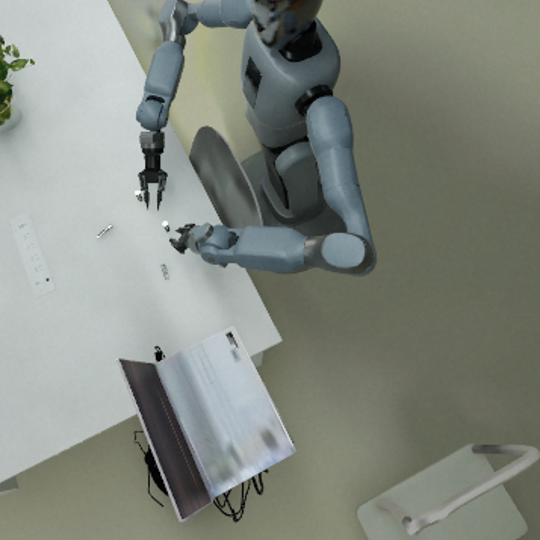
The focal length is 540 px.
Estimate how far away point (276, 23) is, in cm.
120.3
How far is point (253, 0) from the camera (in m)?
1.19
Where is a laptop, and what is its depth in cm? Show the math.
Position in the image: (207, 440)
Opposite edges: (183, 349), (236, 485)
Apparent size = √((236 − 183)² + (485 − 349)²) = 146 px
True size ≈ 35.8 cm
Distance = focal length × true size / apparent size = 540 × 35.8 / 146 = 132.4 cm
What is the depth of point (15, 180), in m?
1.89
